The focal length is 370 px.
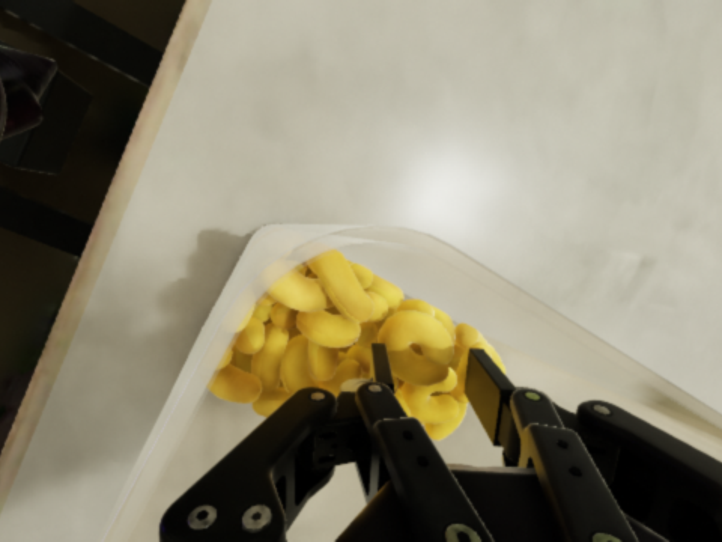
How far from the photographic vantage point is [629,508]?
0.351ft

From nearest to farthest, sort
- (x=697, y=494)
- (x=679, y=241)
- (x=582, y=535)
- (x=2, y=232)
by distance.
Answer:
(x=582, y=535) < (x=697, y=494) < (x=679, y=241) < (x=2, y=232)

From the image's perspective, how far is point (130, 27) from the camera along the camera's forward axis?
0.772 m

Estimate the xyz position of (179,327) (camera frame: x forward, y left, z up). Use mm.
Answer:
(188, 94, -29)

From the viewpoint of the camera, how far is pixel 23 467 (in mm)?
178

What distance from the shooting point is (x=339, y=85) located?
0.191 m

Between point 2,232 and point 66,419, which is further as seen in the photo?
point 2,232

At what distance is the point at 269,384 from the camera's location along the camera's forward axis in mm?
171

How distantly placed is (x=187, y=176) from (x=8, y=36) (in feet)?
3.041

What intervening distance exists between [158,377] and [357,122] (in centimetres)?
17.0

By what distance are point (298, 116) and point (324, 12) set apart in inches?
2.04

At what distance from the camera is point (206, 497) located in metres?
0.073

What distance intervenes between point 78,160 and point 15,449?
2.700 feet

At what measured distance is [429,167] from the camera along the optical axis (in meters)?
0.213

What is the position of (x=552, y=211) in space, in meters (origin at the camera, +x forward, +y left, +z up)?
(0.242, -0.123, 0.038)

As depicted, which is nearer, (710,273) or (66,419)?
(66,419)

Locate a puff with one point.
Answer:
(429, 369)

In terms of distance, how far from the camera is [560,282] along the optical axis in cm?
25.3
